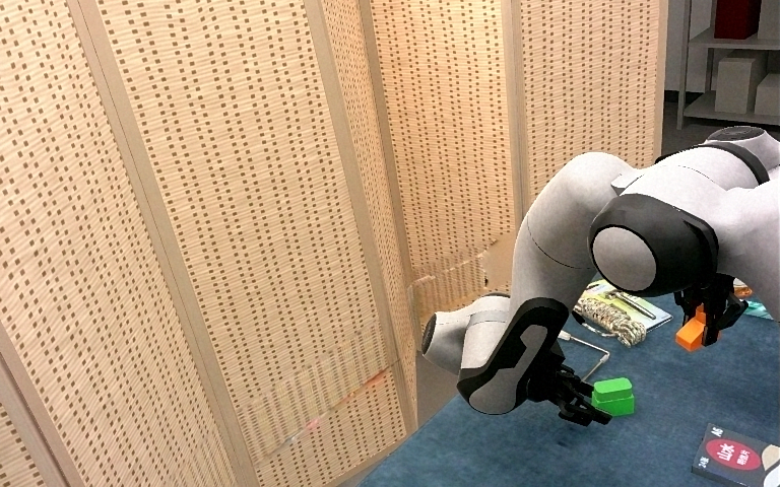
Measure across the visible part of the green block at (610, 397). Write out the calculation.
True size ≈ 6.7 cm
Opposite edges: (592, 401), (632, 394)
Size in the image = sqrt((632 - 592)^2 + (401 - 394)^2) = 41 px
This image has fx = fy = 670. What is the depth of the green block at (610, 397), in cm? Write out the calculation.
Depth = focal length * true size / size in the image = 670 * 6.7 / 41 = 109.5 cm
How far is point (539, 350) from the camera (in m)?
0.851
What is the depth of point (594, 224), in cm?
64.7
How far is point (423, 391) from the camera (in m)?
2.383
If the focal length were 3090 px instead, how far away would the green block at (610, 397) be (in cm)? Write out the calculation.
Depth = focal length * true size / size in the image = 3090 * 6.7 / 41 = 505.0 cm
